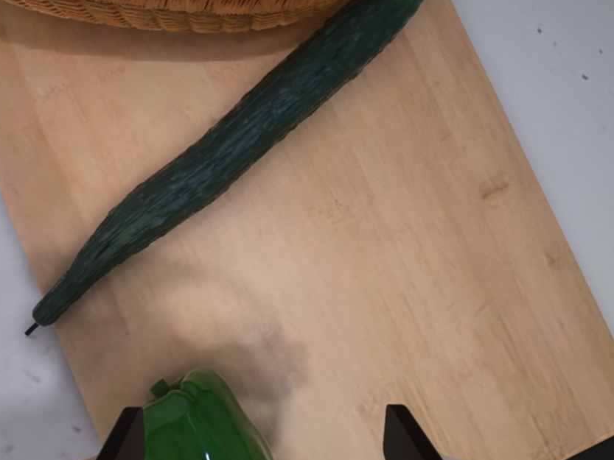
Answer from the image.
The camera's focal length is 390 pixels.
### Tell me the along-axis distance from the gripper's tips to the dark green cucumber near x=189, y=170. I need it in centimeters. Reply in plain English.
Depth-wise, along the approach, the dark green cucumber near x=189, y=170 lies in front of the fingers by 10.7 cm.

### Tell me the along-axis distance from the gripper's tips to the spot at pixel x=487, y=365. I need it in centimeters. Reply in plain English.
Depth-wise, along the approach, the spot at pixel x=487, y=365 lies in front of the fingers by 11.5 cm.

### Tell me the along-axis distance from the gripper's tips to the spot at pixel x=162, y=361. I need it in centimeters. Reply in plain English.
Depth-wise, along the approach, the spot at pixel x=162, y=361 lies in front of the fingers by 10.6 cm.

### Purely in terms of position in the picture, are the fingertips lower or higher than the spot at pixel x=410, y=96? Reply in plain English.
In the picture, the fingertips appear lower than the spot at pixel x=410, y=96.

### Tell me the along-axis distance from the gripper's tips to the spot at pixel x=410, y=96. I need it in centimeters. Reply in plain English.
Depth-wise, along the approach, the spot at pixel x=410, y=96 lies in front of the fingers by 17.0 cm.

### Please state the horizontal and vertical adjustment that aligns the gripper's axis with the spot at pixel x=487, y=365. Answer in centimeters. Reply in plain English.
The alignment correction needed for the spot at pixel x=487, y=365 in the tool frame is 16.2 cm right and 4.1 cm down.

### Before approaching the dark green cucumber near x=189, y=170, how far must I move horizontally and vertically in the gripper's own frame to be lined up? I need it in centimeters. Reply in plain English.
To center the dark green cucumber near x=189, y=170 on the tool axis, the gripper moves 4.1 cm left and 9.2 cm up.

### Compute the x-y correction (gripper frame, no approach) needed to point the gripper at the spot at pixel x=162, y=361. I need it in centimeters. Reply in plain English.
The sideways and vertical offset from the gripper's axis to the spot at pixel x=162, y=361 is 6.4 cm left and 3.4 cm down.

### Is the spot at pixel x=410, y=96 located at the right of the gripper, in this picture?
Yes.

